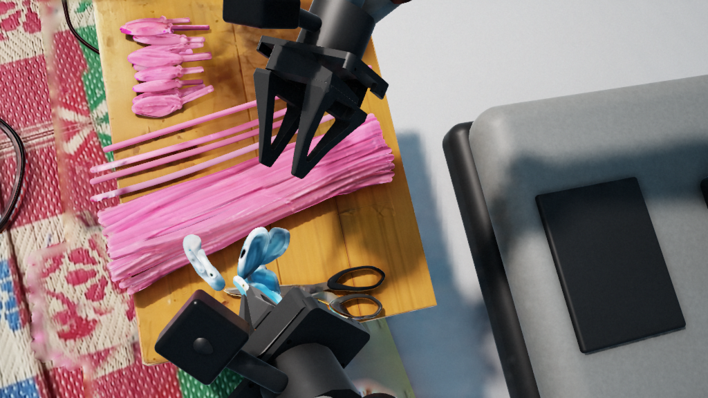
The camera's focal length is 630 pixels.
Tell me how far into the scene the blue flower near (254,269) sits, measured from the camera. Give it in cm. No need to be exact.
About 54 cm
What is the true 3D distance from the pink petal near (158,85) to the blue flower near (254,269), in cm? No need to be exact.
About 25 cm
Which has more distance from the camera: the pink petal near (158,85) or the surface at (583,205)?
The surface at (583,205)
